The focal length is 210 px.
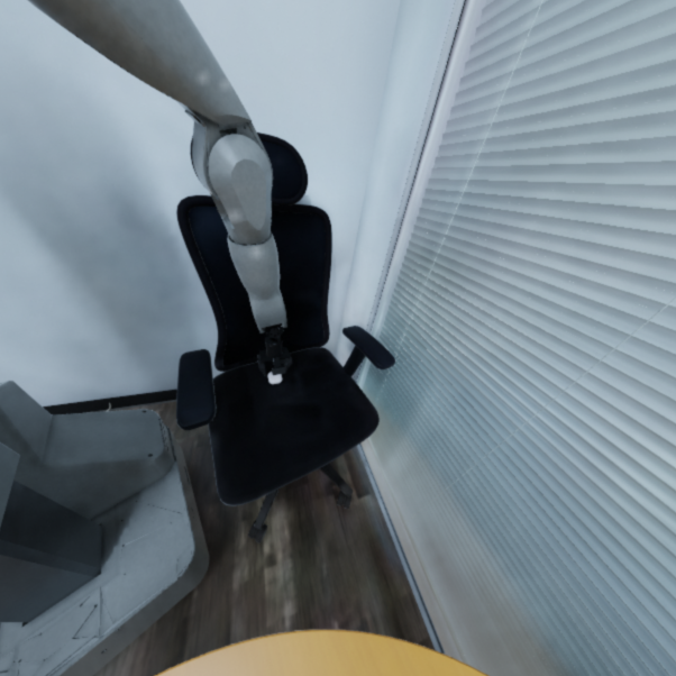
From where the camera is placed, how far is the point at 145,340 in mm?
906

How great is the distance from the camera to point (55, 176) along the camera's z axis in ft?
1.793

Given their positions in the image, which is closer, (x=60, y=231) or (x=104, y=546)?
(x=104, y=546)

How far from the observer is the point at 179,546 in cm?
57.4

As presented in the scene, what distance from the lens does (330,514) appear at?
0.882 m

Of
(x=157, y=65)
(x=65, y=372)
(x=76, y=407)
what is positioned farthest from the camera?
(x=76, y=407)

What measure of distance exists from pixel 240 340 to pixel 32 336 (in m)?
0.781

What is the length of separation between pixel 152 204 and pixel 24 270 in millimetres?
471

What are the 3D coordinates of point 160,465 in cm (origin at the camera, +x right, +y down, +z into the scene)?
(-56.9, 39.9, 65.0)

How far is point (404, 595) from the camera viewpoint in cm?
74.7

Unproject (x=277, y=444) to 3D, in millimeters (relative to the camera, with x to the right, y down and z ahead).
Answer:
(-189, 320, 639)

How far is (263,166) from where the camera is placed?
33.5 cm

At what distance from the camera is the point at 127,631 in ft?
1.656

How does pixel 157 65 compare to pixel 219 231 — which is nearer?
pixel 157 65

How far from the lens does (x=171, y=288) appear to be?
2.661 ft

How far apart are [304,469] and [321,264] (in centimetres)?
73.0

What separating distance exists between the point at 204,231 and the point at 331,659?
87.9 cm

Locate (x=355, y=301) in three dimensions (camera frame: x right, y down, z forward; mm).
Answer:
(75, -182, 998)

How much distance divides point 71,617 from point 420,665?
78.7 cm

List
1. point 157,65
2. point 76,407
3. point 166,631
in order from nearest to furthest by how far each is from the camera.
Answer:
1. point 157,65
2. point 166,631
3. point 76,407

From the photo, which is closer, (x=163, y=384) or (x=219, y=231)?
(x=219, y=231)

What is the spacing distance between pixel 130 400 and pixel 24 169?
0.986m

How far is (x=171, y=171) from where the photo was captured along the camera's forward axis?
2.016ft
